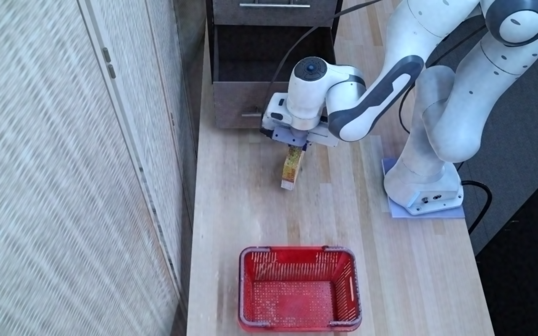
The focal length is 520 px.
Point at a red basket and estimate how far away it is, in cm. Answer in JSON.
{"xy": [290, 253], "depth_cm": 126.3}
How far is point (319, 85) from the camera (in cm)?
112.6
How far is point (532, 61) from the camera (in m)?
1.023
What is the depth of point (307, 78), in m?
1.117
